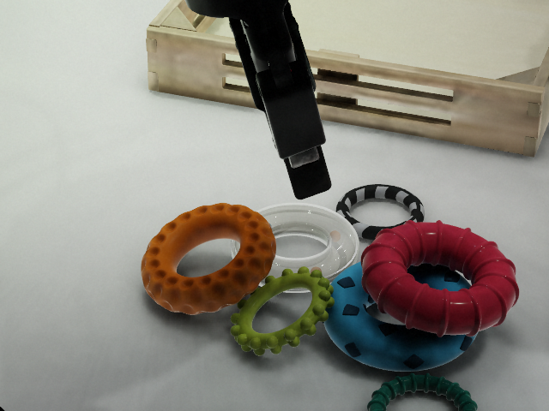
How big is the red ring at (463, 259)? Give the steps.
Actual span ≈ 9.6 cm
Edge pixels: (361, 257), (518, 299)
Span in the image = √((518 - 361)² + (299 - 257)²) = 163 px
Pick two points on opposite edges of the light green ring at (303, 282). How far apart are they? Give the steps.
Actual span ≈ 6.6 cm
Edge pixels: (241, 348), (323, 277)
Span in the image = √((323 - 241)² + (348 - 277)²) = 108 px
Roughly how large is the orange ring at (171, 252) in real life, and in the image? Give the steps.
Actual span ≈ 8.7 cm
Edge pixels: (143, 284), (272, 233)
Span in the image = √((272 - 143)² + (284 - 233)²) = 139 px
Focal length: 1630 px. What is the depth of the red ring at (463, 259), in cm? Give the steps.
Distance from the camera = focal length · actual span / span in the image = 1630 · 9.6 / 163 = 96.0 cm
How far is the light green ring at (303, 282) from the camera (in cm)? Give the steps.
Distance from the camera = focal length · actual span / span in the image = 1630 · 6.6 / 108 = 99.6 cm
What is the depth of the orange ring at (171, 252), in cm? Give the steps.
Distance from the camera = focal length · actual span / span in the image = 1630 · 8.7 / 139 = 102.0 cm
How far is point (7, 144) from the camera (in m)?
1.19
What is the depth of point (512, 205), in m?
1.12
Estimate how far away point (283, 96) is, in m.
0.85
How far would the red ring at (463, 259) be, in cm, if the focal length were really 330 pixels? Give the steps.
Distance from the camera = focal length · actual span / span in the image = 330 · 9.6 / 163 = 19.4 cm
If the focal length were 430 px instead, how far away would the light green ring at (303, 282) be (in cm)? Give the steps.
Distance from the camera = focal length · actual span / span in the image = 430 · 6.6 / 108 = 26.3 cm
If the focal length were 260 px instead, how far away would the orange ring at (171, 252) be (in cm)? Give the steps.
Distance from the camera = focal length · actual span / span in the image = 260 · 8.7 / 139 = 16.3 cm
